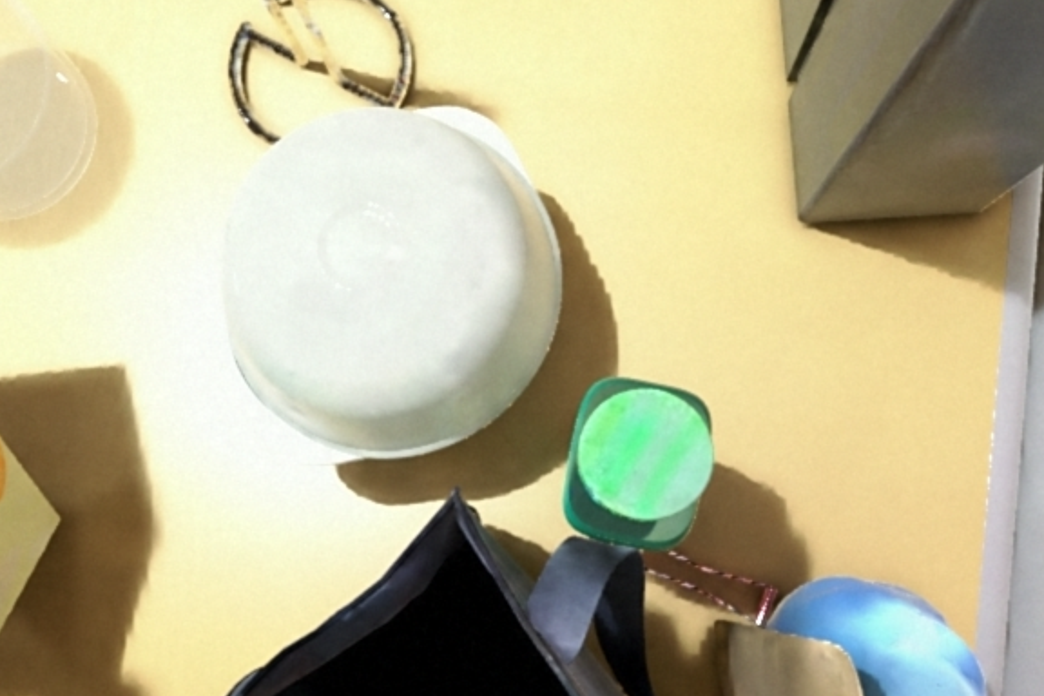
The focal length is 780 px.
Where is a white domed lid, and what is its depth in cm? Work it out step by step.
Location: (370, 345)
Opposite edges: (390, 107), (390, 458)
Size in the image = 458 - 107 = 351 px
True size: about 19.0 cm
Distance from the camera = focal length * true size / size in the image = 780 * 19.0 / 351 = 42.2 cm
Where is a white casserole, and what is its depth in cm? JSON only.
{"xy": [298, 446], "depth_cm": 46.1}
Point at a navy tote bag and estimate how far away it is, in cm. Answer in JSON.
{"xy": [448, 680], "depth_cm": 52.4}
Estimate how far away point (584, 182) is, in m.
0.55
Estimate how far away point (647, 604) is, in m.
0.52
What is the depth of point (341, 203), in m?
0.40
